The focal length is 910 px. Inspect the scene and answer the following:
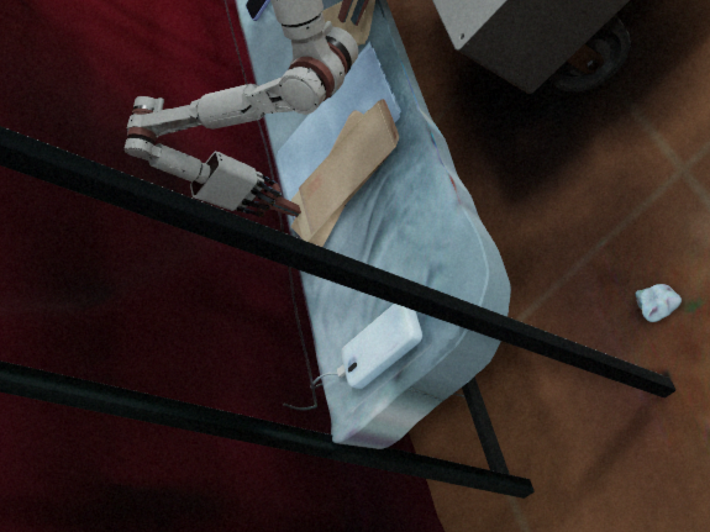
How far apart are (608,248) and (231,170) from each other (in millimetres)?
708

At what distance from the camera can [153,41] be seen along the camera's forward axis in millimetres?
2406

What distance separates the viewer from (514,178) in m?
1.939

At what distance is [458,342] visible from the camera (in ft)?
4.114

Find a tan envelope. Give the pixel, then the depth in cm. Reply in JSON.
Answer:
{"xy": [345, 170], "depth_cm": 159.5}

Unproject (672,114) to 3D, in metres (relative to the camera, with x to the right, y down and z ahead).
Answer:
(0.578, -0.277, 1.678)

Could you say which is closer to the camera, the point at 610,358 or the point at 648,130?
the point at 610,358

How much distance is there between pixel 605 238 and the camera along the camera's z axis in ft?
5.613

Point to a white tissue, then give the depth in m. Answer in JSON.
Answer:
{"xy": [664, 298], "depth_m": 1.556}

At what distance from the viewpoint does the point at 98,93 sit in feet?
6.966

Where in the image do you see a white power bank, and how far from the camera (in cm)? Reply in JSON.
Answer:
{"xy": [403, 324], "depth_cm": 135.0}

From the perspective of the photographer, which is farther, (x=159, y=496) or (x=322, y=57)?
(x=159, y=496)

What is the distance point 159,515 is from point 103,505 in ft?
0.306

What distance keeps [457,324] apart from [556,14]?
2.054 ft

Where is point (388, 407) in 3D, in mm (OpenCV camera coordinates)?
(49, 207, 1331)

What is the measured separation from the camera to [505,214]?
6.324 feet

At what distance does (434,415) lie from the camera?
191.7 centimetres

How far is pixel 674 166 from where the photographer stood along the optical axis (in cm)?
164.1

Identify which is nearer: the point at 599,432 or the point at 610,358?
the point at 610,358

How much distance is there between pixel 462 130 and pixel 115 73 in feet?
2.823
